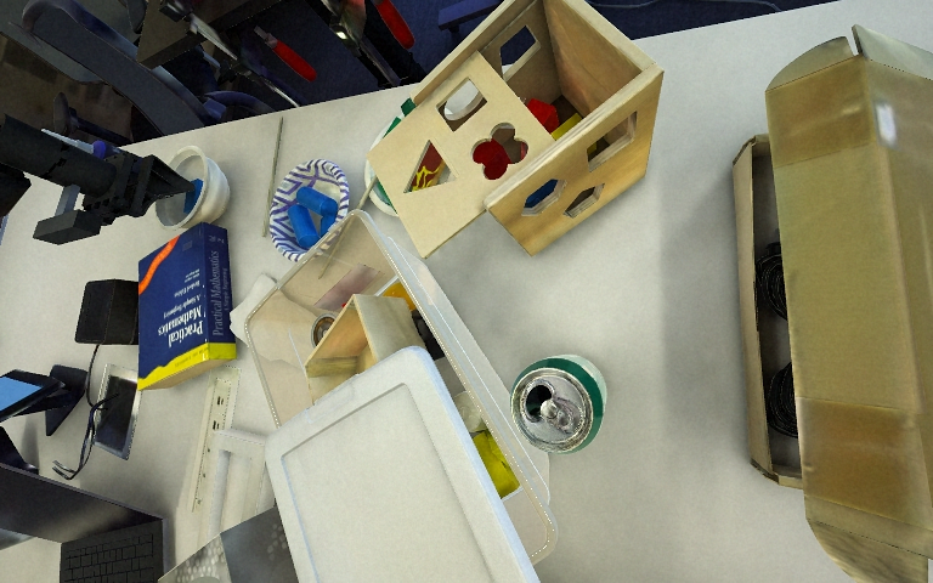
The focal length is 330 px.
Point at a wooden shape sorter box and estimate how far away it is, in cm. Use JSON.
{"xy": [621, 117], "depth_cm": 22.4}
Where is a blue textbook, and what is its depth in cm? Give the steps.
Position in the image: (194, 282)
Endpoints: (176, 236), (187, 380)
Size in pixels = √((187 − 176)² + (380 − 236)²) = 144 px
Real size ≈ 24.8 cm
Distance = focal length × real size / size in pixels = 330 × 24.8 / 144 = 56.8 cm
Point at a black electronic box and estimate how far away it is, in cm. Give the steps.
Position in the image: (101, 320)
Endpoints: (106, 279), (106, 344)
Size in pixels = 344 − 279 = 65 px
Real size ≈ 12.0 cm
Distance = focal length × real size / size in pixels = 330 × 12.0 / 65 = 60.9 cm
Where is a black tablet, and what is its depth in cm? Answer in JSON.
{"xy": [52, 395], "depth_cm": 71.2}
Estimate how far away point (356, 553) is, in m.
0.264
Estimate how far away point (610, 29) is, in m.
0.221
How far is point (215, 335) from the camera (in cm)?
51.8
